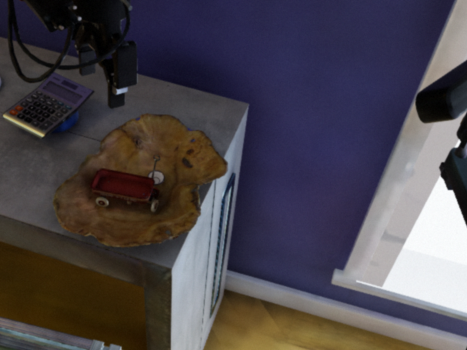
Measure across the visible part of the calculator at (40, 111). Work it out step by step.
Physical size ≈ 14.3 cm
Endpoints: (20, 128), (76, 83)
Apparent size = √((76 - 20)² + (128 - 83)²) = 72 px
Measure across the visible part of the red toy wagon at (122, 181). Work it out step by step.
Physical size ≈ 10.3 cm
Endpoints: (91, 180), (154, 183)
Apparent size = √((154 - 91)² + (183 - 180)²) = 63 px
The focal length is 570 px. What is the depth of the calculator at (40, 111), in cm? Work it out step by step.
Depth = focal length × physical size / apparent size = 570 × 14.3 / 72 = 113.2 cm
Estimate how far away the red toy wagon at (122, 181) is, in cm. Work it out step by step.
Depth = focal length × physical size / apparent size = 570 × 10.3 / 63 = 93.2 cm
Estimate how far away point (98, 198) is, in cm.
93.4
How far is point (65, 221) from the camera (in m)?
0.88
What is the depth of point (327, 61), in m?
1.11
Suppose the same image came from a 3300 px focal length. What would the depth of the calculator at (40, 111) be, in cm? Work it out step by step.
Depth = focal length × physical size / apparent size = 3300 × 14.3 / 72 = 655.4 cm
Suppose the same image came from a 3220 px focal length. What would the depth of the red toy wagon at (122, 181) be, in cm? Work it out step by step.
Depth = focal length × physical size / apparent size = 3220 × 10.3 / 63 = 526.4 cm
